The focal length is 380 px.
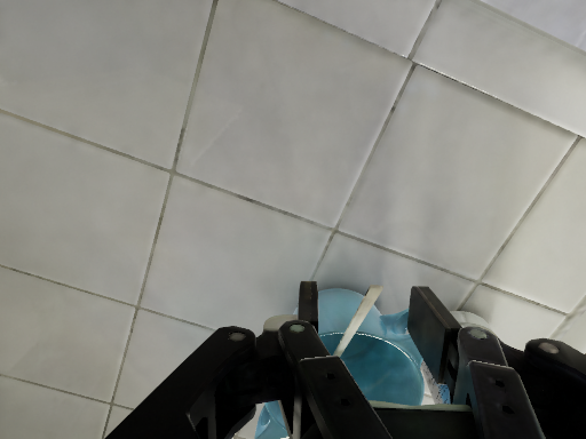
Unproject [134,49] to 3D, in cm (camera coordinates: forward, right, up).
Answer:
(21.4, -8.8, 9.5)

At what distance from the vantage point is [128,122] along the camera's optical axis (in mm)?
230

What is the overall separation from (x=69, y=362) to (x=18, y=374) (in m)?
0.05

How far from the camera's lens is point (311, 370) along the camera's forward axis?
0.09 m

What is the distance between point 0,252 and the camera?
0.27m

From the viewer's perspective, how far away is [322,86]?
220 mm

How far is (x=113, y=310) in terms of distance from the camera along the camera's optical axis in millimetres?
289

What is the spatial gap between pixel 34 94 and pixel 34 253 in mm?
111

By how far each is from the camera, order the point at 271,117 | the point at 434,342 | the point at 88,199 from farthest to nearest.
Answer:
the point at 88,199
the point at 271,117
the point at 434,342

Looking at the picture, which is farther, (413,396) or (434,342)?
(413,396)

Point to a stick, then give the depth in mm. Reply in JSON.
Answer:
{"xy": [362, 309], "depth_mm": 164}

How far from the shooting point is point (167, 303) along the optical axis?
0.936ft

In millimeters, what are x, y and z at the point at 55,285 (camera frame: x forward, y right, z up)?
(280, -173, -48)

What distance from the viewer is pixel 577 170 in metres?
0.24

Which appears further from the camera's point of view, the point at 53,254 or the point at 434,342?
the point at 53,254

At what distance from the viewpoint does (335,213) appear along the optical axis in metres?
0.25

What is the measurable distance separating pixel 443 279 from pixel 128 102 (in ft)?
0.78

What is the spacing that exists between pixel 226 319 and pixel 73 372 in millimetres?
141
